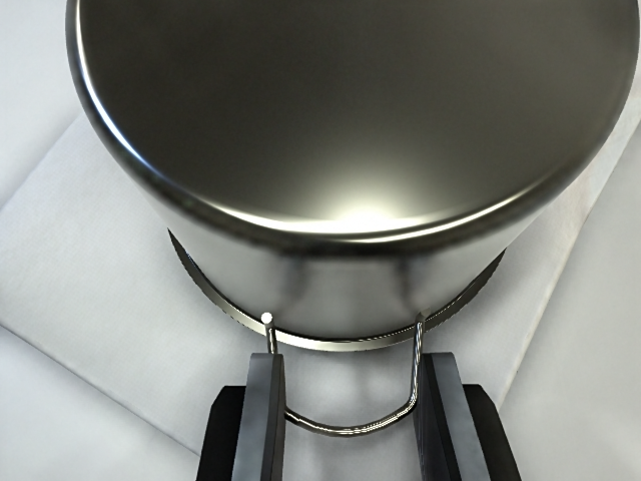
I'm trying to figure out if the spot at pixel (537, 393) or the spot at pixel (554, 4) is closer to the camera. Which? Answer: the spot at pixel (554, 4)
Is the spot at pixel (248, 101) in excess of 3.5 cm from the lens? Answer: yes
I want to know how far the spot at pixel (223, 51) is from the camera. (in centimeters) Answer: 7.8 cm
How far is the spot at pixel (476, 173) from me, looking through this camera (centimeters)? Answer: 7.1 cm
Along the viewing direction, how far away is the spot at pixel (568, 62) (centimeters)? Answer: 7.7 cm
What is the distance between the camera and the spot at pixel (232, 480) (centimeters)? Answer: 8.8 cm
